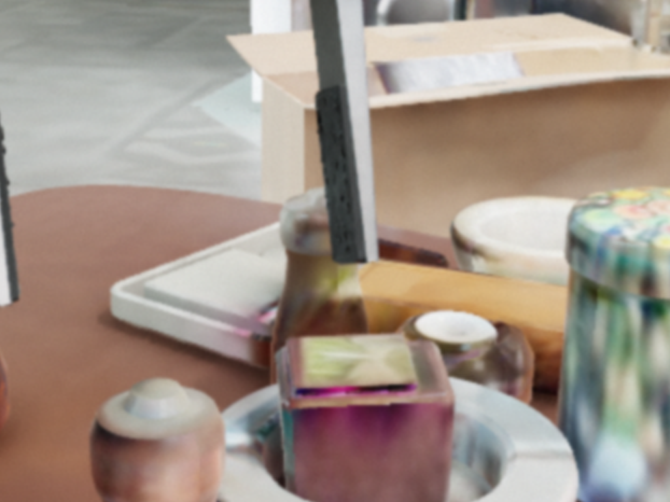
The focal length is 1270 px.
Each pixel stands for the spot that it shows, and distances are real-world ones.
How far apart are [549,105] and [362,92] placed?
53.43 inches

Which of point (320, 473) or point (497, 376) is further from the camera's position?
point (497, 376)

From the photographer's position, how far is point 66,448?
0.601 m

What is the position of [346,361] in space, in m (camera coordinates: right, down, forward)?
(0.005, 0.045, 0.525)

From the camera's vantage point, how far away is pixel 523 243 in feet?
2.606

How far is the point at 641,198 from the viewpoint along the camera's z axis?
0.553 meters

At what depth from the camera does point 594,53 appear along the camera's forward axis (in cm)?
197.5

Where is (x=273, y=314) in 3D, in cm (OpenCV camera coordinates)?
(-3.3, 3.4, 69.2)

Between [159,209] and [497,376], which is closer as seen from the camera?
[497,376]

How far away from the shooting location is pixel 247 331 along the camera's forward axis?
0.681 meters

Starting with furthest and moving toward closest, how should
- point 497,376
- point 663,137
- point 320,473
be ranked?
point 663,137 > point 497,376 > point 320,473

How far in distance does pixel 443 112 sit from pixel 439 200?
0.382 ft

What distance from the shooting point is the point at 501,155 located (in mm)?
1677

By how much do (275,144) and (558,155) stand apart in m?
0.384

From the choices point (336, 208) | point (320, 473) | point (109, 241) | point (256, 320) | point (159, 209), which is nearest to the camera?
point (336, 208)

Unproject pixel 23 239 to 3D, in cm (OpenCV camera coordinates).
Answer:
(-21.5, -0.8, 87.9)

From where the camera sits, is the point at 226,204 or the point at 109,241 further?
the point at 226,204

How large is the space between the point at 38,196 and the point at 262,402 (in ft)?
1.509

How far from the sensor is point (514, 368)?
2.034ft

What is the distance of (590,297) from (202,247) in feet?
1.287

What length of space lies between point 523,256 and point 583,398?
170 millimetres

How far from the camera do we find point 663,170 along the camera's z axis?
181.5cm

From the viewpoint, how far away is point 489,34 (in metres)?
2.000
